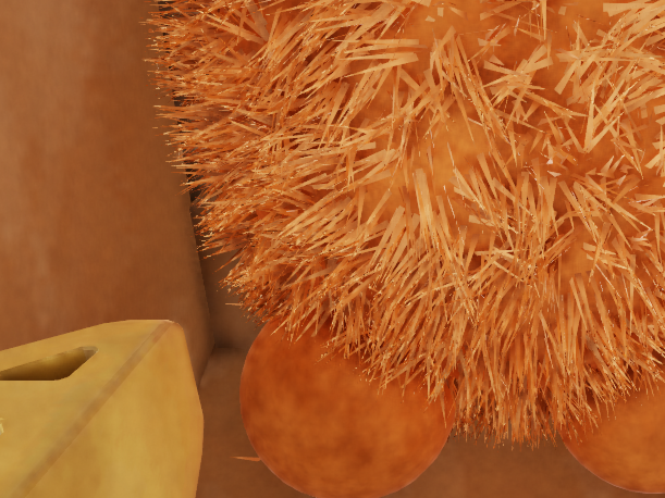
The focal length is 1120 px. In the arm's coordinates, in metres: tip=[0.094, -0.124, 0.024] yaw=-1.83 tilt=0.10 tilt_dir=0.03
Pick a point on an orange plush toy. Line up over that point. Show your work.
Orange plush toy: pixel (598, 197)
Going straight down, the gripper lands at: (561, 195)
Offset right in the image: about 0.004 m
Offset up in the image: about 0.000 m
Image right, in the arm's axes = (cos(yaw), sin(yaw)) = (cos(-1.83), sin(-1.83)) = (-0.256, -0.967)
Image up, in the arm's axes = (-sin(yaw), cos(yaw)) = (0.967, -0.256)
Move = offset right * image right + offset up * image up = 0.004 * (-0.256, -0.967) + 0.000 * (0.967, -0.256) = (-0.001, -0.004) m
Target = tip + move = (0.094, -0.124) + (-0.001, -0.004) = (0.093, -0.128) m
Length of the move = sqrt((-0.001)^2 + (-0.004)^2) = 0.004 m
Lined up before the move (within 0.02 m)? 0.004 < 0.02, so yes
